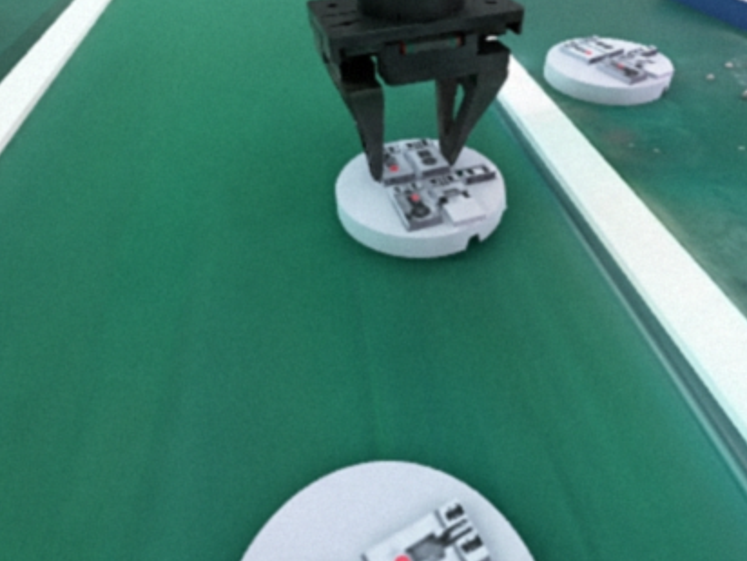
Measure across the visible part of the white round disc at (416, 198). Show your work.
Physical size ~ 10.2 cm
Endpoints: (337, 204), (505, 192)
Size in pixels = sqrt((505 - 337)**2 + (204 - 192)**2) = 168 px
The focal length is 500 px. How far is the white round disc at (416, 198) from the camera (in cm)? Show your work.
Depth = focal length * physical size / size in pixels = 500 * 10.2 / 168 = 30.4 cm
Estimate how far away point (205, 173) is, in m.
0.364
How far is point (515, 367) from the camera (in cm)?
23.9
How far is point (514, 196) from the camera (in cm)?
33.5
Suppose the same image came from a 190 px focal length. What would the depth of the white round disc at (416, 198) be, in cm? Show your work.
Depth = focal length * physical size / size in pixels = 190 * 10.2 / 168 = 11.5 cm
